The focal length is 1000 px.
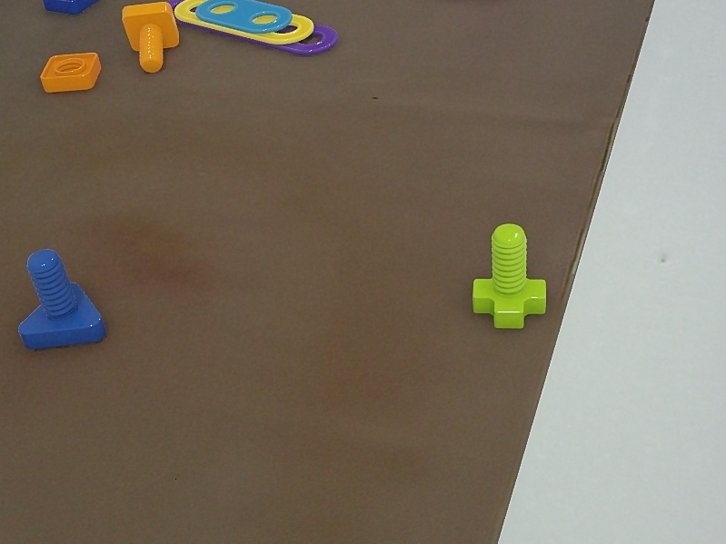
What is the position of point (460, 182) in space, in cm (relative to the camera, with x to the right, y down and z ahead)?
(7.0, -6.4, 71.4)

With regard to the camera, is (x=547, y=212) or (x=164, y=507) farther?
(x=547, y=212)

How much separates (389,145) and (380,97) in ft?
0.245

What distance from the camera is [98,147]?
2.622 ft

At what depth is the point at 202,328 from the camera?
61.9 centimetres

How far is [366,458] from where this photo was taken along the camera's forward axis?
0.526m

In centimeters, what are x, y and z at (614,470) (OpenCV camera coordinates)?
(12.9, 10.2, 50.6)

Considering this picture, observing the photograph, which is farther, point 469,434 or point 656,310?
point 656,310

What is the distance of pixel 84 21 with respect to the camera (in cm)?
98.9

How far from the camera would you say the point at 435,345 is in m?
0.587

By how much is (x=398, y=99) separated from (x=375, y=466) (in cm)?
38.1

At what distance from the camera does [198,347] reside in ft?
1.989

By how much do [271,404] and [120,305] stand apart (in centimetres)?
14.2

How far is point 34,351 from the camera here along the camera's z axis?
618 millimetres

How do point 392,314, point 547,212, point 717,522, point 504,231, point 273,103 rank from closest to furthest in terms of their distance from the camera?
point 717,522 < point 504,231 < point 392,314 < point 547,212 < point 273,103

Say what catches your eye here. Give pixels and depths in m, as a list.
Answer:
- long purple plate (330, 40): 0.898 m
- yellow plate (185, 6): 0.972 m
- light green screw (496, 293): 0.595 m
- orange square nut (54, 78): 0.868 m
- blue screw (59, 307): 0.609 m
- orange screw (141, 30): 0.898 m

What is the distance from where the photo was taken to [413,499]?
0.502 m

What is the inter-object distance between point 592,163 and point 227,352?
301 millimetres
